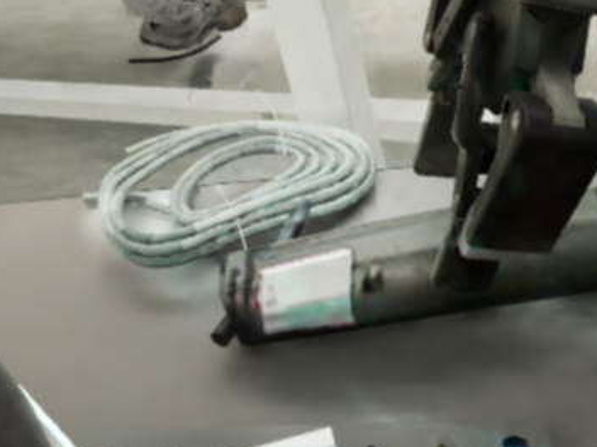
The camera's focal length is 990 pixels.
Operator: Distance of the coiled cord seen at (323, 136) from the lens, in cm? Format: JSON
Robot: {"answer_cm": 50.4}
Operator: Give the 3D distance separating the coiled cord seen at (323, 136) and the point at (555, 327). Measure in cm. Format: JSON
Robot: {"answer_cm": 16.3}
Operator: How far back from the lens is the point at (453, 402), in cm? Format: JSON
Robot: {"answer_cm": 38.4}
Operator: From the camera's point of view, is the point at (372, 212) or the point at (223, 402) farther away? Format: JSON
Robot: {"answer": "point at (372, 212)"}
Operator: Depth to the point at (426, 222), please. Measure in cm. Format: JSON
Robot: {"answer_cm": 39.8}
